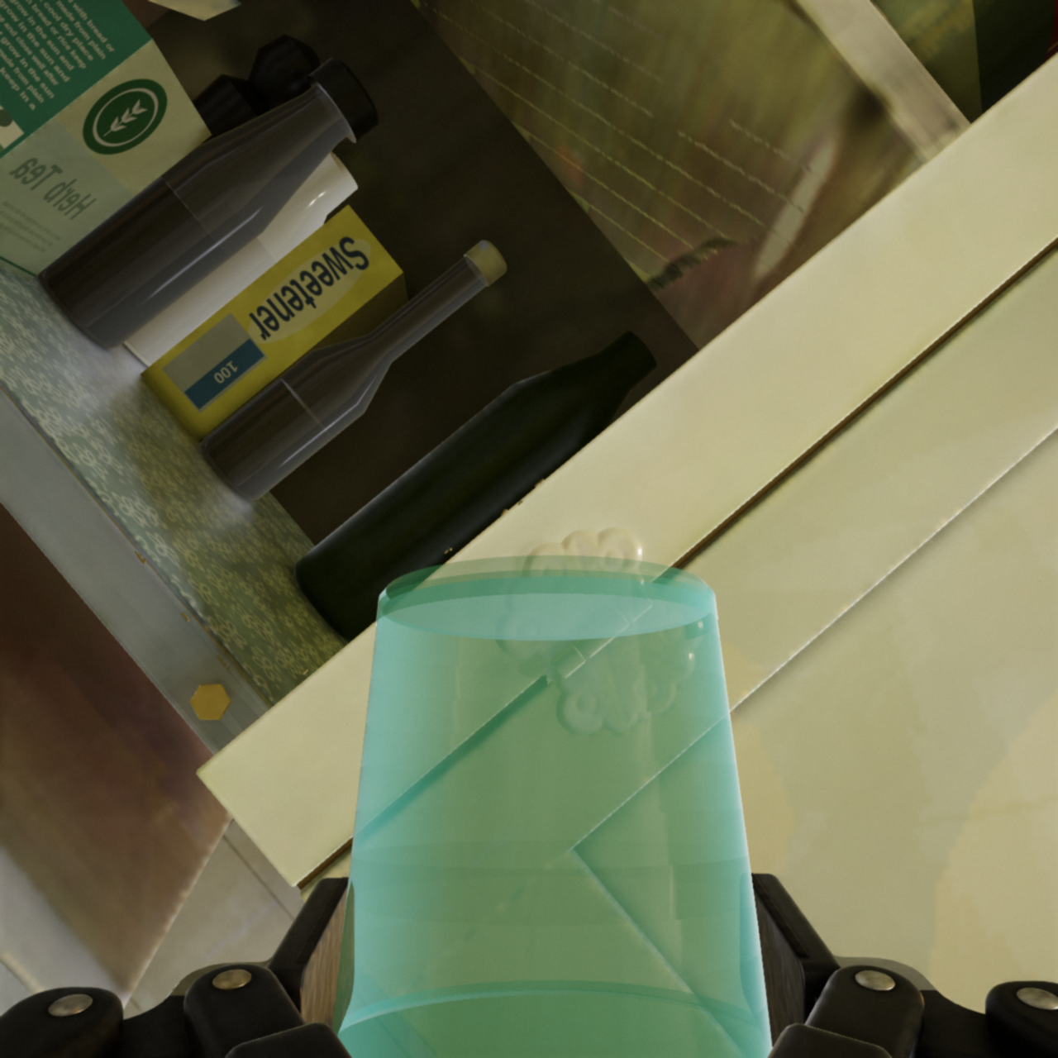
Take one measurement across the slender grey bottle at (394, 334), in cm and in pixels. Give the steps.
Real size: about 19.4 cm
Edge pixels: (221, 476), (498, 251)
Size in the image = sqrt((498 - 221)^2 + (476 - 251)^2) = 357 px
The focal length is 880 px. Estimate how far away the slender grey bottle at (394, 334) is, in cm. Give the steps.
Depth = focal length * real size / size in the image = 880 * 19.4 / 357 = 47.8 cm
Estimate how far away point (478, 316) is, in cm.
57.8
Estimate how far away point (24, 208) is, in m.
0.354
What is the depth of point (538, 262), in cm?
58.1
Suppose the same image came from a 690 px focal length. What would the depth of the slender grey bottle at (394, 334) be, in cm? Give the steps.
Depth = focal length * real size / size in the image = 690 * 19.4 / 357 = 37.5 cm
